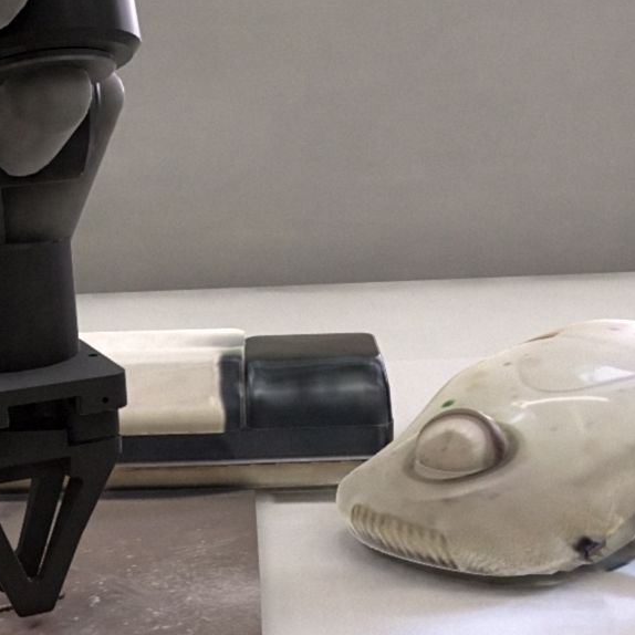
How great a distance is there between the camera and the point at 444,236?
3.972 ft

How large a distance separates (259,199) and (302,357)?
17.91 inches

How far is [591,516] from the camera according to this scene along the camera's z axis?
64.4 centimetres

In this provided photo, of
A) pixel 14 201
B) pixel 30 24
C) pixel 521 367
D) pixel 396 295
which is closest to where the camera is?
pixel 30 24

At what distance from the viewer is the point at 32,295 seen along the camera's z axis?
55.5 cm

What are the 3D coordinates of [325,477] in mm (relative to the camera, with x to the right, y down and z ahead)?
(4, 77, 742)

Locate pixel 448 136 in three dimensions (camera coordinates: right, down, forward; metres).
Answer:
(0.101, -0.139, 1.193)

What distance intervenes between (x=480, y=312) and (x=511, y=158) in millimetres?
156

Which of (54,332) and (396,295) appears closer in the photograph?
(54,332)

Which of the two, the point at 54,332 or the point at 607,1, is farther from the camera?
the point at 607,1

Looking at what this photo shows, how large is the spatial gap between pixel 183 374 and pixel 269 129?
1.557 feet

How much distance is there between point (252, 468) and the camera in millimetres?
739

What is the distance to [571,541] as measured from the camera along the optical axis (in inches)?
24.92

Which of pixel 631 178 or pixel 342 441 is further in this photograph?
pixel 631 178

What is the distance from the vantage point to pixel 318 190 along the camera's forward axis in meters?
1.19

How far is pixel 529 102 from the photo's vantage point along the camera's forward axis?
1.19 meters

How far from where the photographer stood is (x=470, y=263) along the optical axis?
121.8cm

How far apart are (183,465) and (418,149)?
0.52 metres

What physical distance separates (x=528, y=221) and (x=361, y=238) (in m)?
0.13

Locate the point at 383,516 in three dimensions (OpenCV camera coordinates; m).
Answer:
(0.027, 0.082, 0.636)

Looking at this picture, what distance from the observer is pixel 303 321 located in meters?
1.09

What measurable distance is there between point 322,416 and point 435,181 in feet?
1.63

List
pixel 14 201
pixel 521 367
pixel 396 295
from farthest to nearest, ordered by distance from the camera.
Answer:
pixel 396 295, pixel 521 367, pixel 14 201
